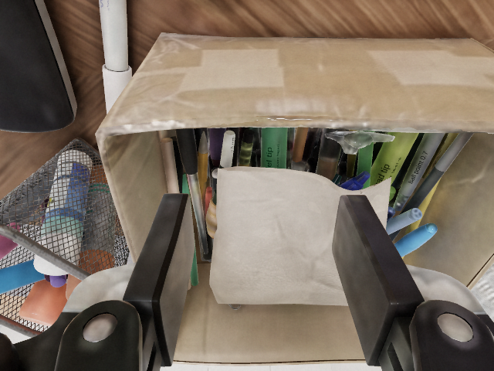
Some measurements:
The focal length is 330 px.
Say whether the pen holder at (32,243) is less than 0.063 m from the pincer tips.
No.
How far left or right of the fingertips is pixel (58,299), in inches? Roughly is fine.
5 in to the left.
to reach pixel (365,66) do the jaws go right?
Yes.
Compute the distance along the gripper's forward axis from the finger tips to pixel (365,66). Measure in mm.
96 mm.
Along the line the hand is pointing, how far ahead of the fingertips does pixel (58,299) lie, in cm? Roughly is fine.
7 cm.
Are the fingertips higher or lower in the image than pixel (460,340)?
Higher.
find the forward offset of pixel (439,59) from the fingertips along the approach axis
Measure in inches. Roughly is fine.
4 in.
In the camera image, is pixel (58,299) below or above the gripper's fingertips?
Below.
